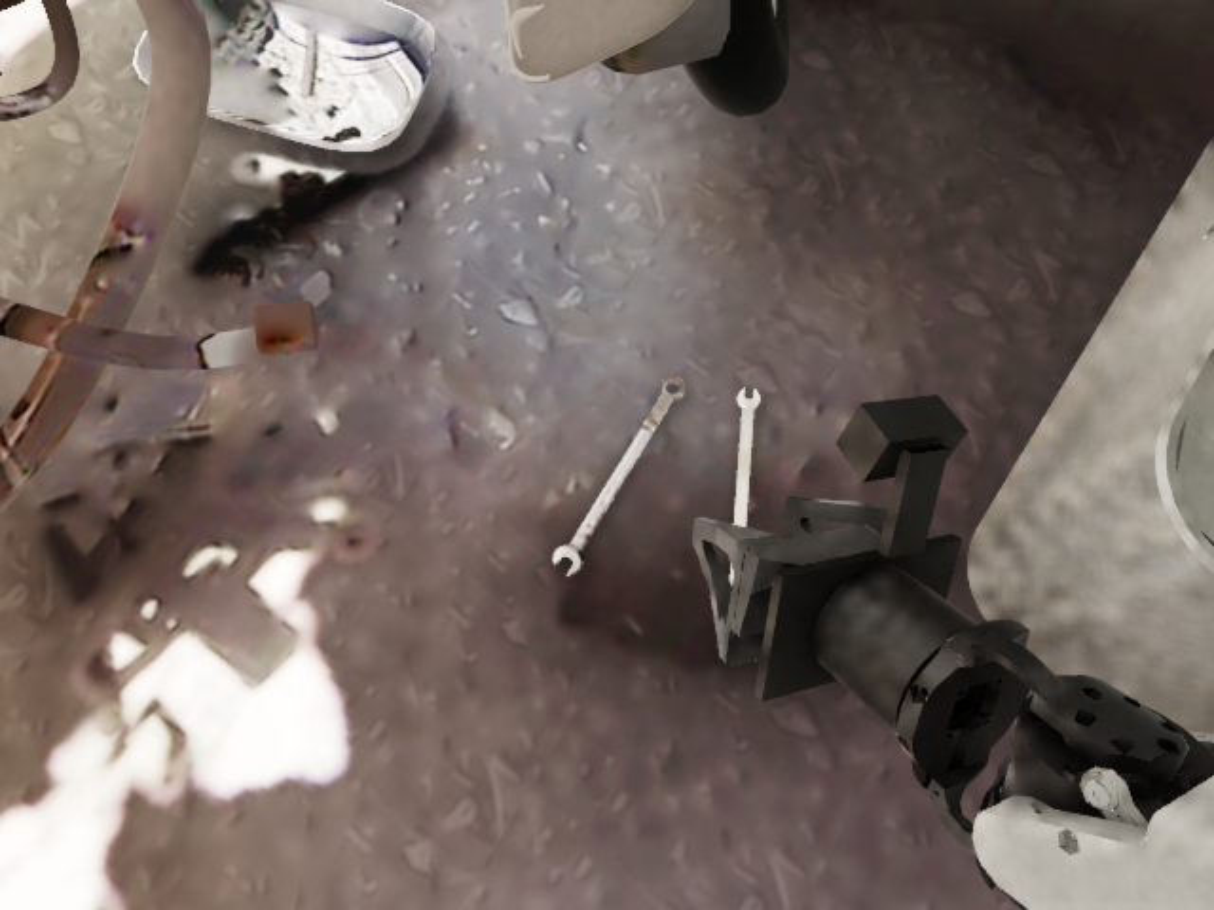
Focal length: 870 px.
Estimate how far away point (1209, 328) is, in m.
0.357
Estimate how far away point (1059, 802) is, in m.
0.278
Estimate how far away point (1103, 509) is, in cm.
36.8
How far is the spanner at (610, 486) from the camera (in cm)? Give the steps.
Actual span ≈ 14.6 cm
Edges: (569, 557), (675, 377)
Apparent span = √((675 - 569)² + (557 - 377)²) = 209 px
Distance = focal length × actual span / apparent span = 870 × 14.6 / 209 = 60.8 cm
